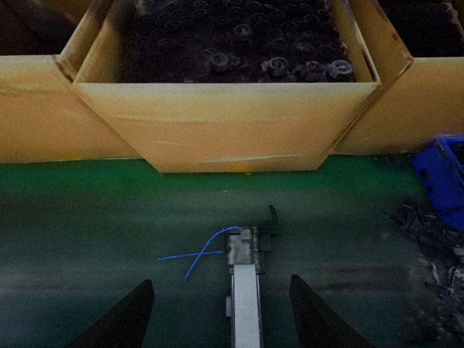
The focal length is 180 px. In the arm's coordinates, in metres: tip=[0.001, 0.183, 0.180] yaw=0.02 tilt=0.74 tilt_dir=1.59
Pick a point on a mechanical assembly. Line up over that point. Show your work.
Mechanical assembly: at (249, 251)
Going straight down, the gripper lands at: (227, 264)
Error right in the image ≈ 0.026 m
Error up in the image ≈ 0.017 m
Image right, in the arm's axes = (cos(yaw), sin(yaw)) = (cos(0.02), sin(0.02)) = (1.000, 0.020)
Image up, in the arm's axes = (-sin(yaw), cos(yaw)) = (-0.020, 1.000)
Move = error right × image right + error up × image up = 0.026 × (1.000, 0.020) + 0.017 × (-0.020, 1.000) = (0.026, 0.018) m
Goal = tip + move = (0.001, 0.183) + (0.026, 0.018) = (0.027, 0.201) m
Length of the move = √(0.026² + 0.018²) = 0.032 m
Lined up before moving (within 0.02 m)? 0.032 ≥ 0.02, so no
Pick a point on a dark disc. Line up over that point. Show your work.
Dark disc: at (313, 73)
Going straight down, the gripper lands at: (227, 264)
Error right in the image ≈ 0.088 m
Error up in the image ≈ 0.182 m
Image right, in the arm's axes = (cos(yaw), sin(yaw)) = (cos(0.02), sin(0.02)) = (1.000, 0.020)
Image up, in the arm's axes = (-sin(yaw), cos(yaw)) = (-0.020, 1.000)
Move = error right × image right + error up × image up = 0.088 × (1.000, 0.020) + 0.182 × (-0.020, 1.000) = (0.084, 0.184) m
Goal = tip + move = (0.001, 0.183) + (0.084, 0.184) = (0.085, 0.367) m
Length of the move = √(0.084² + 0.184²) = 0.202 m
Lined up before moving (within 0.02 m)? 0.202 ≥ 0.02, so no
